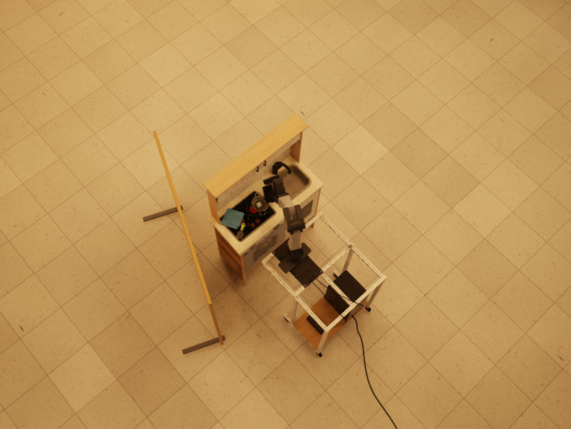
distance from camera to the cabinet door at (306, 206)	378 centimeters
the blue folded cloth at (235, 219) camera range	356 centimeters
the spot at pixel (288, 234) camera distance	396 centimeters
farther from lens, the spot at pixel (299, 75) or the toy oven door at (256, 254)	the spot at pixel (299, 75)
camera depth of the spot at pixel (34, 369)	387 centimeters
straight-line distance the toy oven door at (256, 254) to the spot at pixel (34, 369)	156 centimeters
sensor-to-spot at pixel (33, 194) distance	434 centimeters
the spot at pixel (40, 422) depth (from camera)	374 centimeters
